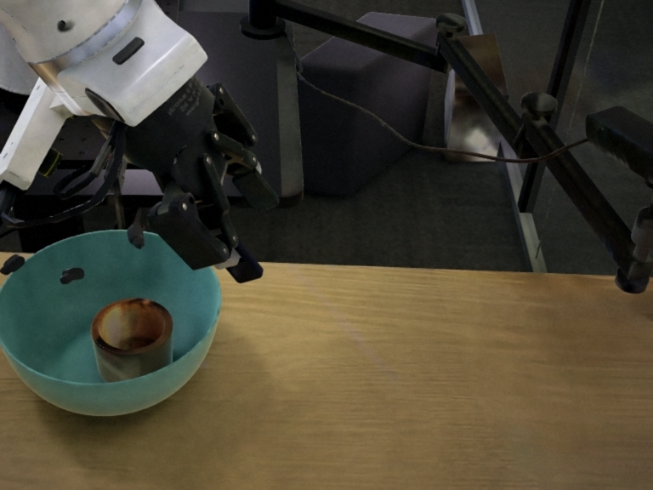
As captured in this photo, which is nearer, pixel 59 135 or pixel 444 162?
pixel 59 135

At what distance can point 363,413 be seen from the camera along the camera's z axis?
0.780 m

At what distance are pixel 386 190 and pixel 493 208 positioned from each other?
0.242m

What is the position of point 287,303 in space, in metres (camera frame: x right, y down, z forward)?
(-0.034, 0.051, 0.870)

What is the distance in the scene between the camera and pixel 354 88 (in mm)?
2037

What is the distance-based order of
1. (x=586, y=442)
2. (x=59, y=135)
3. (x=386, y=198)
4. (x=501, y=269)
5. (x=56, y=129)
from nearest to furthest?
(x=56, y=129)
(x=586, y=442)
(x=59, y=135)
(x=501, y=269)
(x=386, y=198)

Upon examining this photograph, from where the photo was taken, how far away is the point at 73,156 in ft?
3.524

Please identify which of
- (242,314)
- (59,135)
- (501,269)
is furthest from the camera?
(501,269)

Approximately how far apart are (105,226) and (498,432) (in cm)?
146.1

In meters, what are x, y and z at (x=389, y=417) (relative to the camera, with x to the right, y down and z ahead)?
(0.049, 0.134, 0.778)

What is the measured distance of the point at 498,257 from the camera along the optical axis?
6.876ft

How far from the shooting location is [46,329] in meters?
0.809

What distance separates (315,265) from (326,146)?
124.6 cm

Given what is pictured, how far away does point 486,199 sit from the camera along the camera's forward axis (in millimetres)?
2248

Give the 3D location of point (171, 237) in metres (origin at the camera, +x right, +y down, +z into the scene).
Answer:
(-0.104, -0.005, 0.670)

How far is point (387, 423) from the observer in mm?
773

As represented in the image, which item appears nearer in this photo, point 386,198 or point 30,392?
point 30,392

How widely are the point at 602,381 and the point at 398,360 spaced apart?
0.169 m

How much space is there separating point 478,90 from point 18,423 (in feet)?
2.066

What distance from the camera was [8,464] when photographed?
0.722 metres

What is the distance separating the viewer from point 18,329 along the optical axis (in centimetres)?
78.1

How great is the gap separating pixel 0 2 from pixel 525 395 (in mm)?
492

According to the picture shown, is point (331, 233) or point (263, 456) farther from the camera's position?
point (331, 233)
